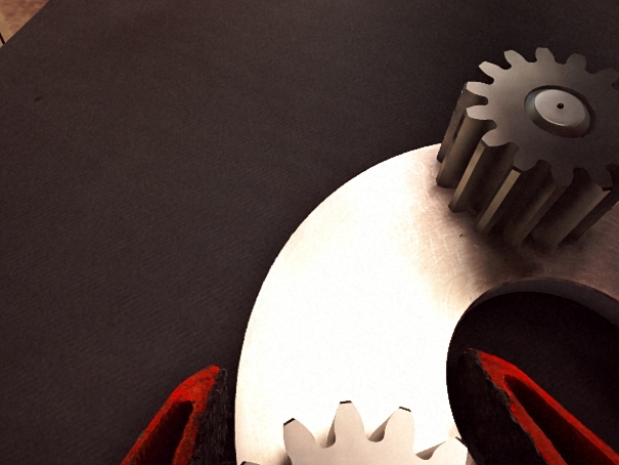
line length the spot at pixel [471, 420] to the silver planetary gear at [534, 164] (centimeters) = 5.2
farther from camera (the spot at pixel [265, 226] vs the silver planetary gear at [534, 164]) = spot at pixel [265, 226]
3D distance between the spot at pixel [112, 152] and the spot at pixel [470, 119] (centimeters) = 9.9
